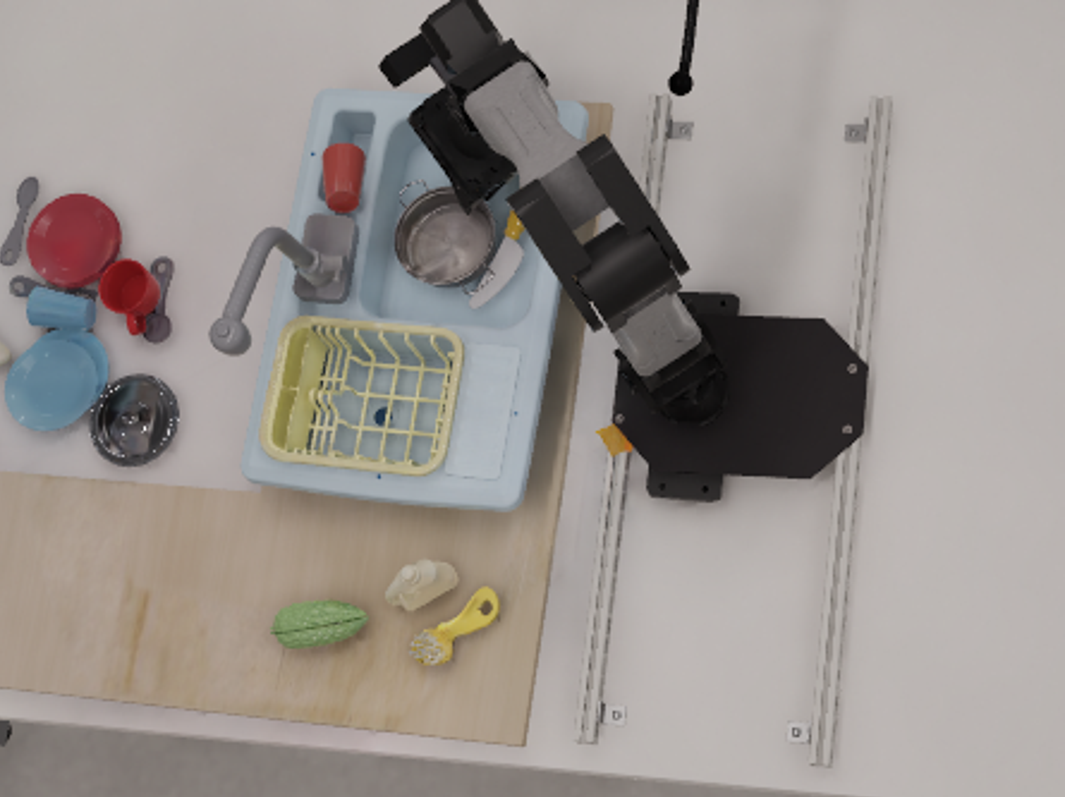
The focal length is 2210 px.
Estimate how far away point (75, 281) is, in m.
2.273
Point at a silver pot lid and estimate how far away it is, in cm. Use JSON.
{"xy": [135, 422], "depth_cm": 221.5}
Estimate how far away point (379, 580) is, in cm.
209.8
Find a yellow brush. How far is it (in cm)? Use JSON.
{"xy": [429, 652], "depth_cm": 204.5}
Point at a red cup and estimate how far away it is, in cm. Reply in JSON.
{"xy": [341, 163], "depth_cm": 209.8}
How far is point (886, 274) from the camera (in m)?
2.055
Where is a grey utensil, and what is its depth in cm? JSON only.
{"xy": [159, 333], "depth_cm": 224.3}
